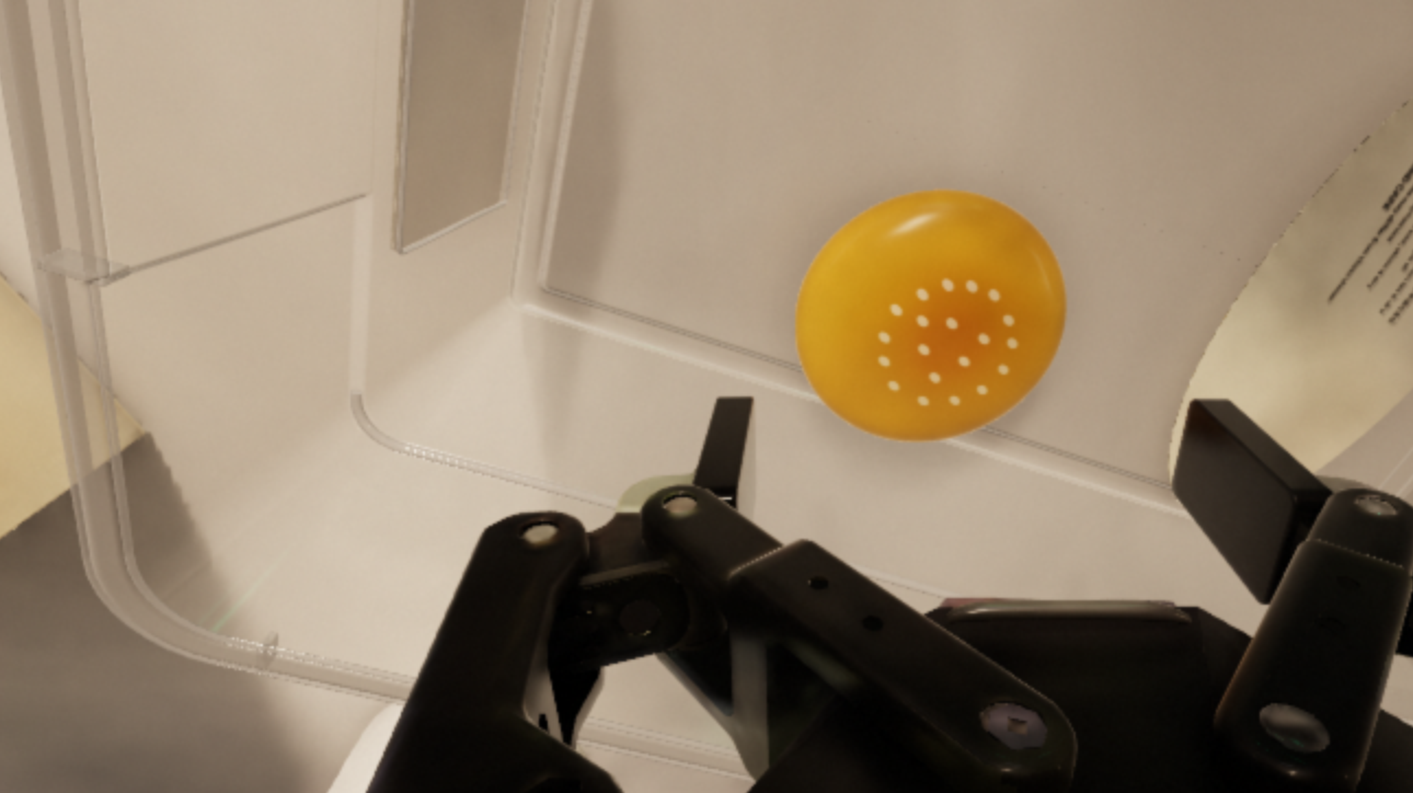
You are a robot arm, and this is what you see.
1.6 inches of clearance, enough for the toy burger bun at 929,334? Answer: no
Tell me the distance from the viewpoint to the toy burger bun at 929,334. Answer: roughly 20.2 centimeters
